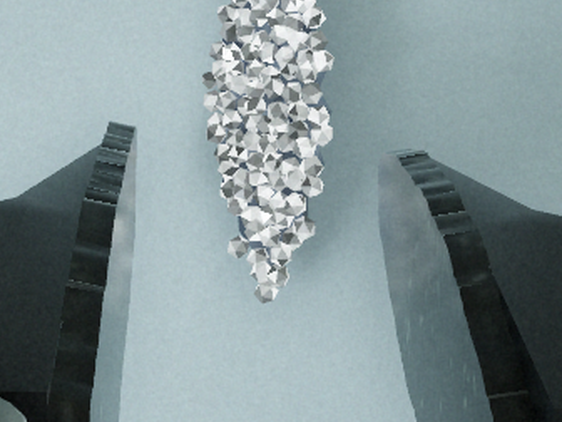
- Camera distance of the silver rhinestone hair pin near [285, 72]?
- 14.1 cm.
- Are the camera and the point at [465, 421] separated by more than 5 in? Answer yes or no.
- No.
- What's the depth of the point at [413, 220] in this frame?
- 11.1 cm.
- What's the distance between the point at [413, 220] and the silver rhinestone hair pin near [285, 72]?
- 3.6 cm.
